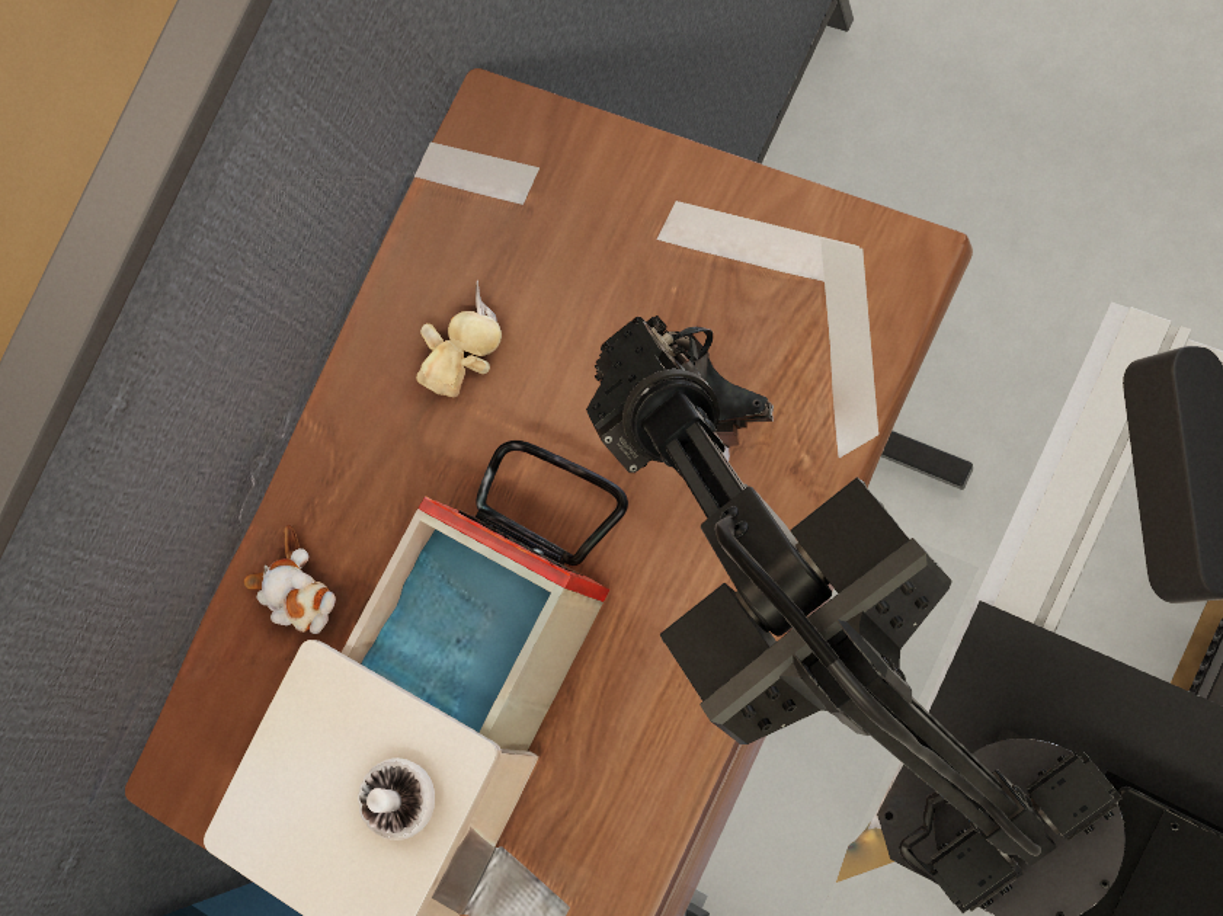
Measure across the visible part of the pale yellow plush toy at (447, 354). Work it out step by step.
Actual size ≈ 7.2 cm
Edge pixels: (417, 380), (495, 315)
Size in the image = √((495 - 417)² + (380 - 315)²) = 102 px
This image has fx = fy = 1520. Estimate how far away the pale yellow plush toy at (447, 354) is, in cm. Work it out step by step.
Depth = focal length × actual size / size in the image = 1520 × 7.2 / 102 = 107.3 cm
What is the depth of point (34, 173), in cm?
134.9
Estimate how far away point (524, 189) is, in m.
1.10
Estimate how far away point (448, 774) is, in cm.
92.6
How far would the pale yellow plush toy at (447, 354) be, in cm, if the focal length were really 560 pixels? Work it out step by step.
Depth = focal length × actual size / size in the image = 560 × 7.2 / 102 = 39.5 cm
